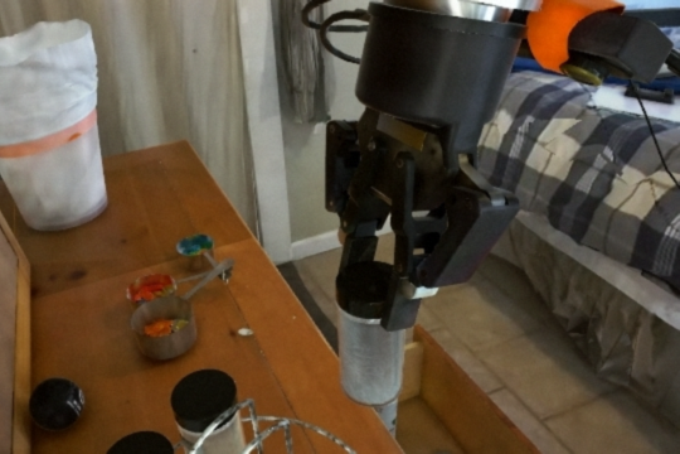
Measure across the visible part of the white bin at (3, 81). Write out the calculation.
Physical size ~ 36.4 cm
Opposite edges: (9, 36), (51, 230)
Size in pixels = sqrt((51 - 9)**2 + (230 - 36)**2) = 198 px
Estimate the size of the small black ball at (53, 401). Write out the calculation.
Physical size ~ 5.9 cm
Opposite edges: (37, 385), (74, 422)
Size in pixels = sqrt((74 - 37)**2 + (422 - 385)**2) = 52 px
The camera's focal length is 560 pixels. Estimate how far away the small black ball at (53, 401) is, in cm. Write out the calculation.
Depth = focal length * physical size / size in pixels = 560 * 5.9 / 52 = 63.5 cm
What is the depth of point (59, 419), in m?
0.633
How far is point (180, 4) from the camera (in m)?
1.618
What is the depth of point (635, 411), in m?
1.622
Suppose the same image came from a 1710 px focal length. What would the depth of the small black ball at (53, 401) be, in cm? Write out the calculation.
Depth = focal length * physical size / size in pixels = 1710 * 5.9 / 52 = 194.0 cm
